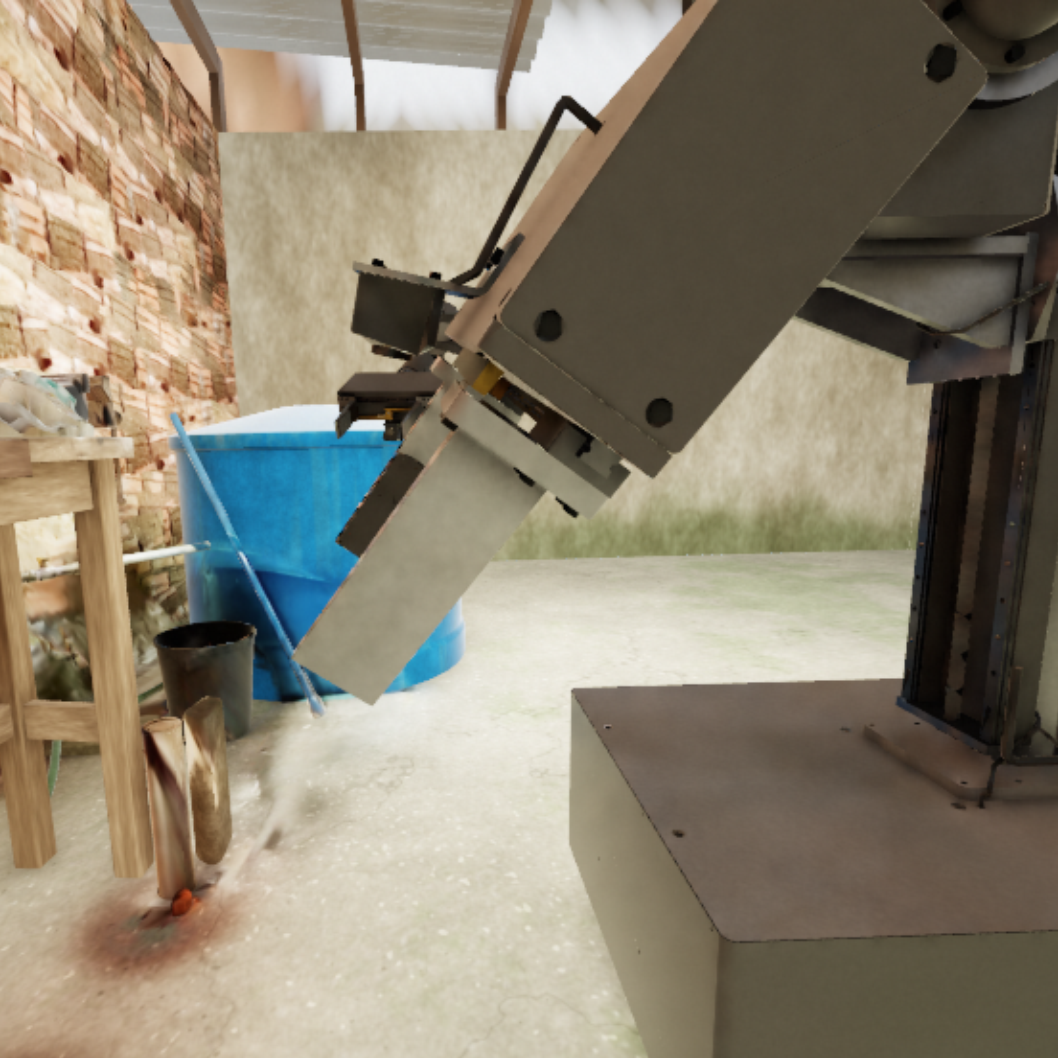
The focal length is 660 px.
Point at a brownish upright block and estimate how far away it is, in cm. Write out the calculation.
Position in the image: (219, 828)
Endpoints: (202, 699), (215, 864)
Size in pixels = √((215 - 202)² + (864 - 699)²) = 166 px
True size ≈ 28.3 cm
Distance from the camera = focal length · true size / size in pixels = 660 · 28.3 / 166 = 112.5 cm
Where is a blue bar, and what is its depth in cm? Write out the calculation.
Position in the image: (299, 671)
Endpoints: (170, 414), (321, 716)
Size in pixels = √((321 - 170)² + (716 - 414)²) = 338 px
True size ≈ 89.5 cm
Distance from the camera = focal length · true size / size in pixels = 660 · 89.5 / 338 = 174.8 cm
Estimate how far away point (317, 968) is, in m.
0.92
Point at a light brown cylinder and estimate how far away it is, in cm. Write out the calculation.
Position in the image: (169, 759)
Endpoints: (161, 719), (177, 891)
Size in pixels = √((177 - 161)² + (891 - 719)²) = 173 px
True size ≈ 27.9 cm
Distance from the camera = focal length · true size / size in pixels = 660 · 27.9 / 173 = 106.4 cm
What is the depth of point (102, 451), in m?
0.97
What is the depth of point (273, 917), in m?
1.02
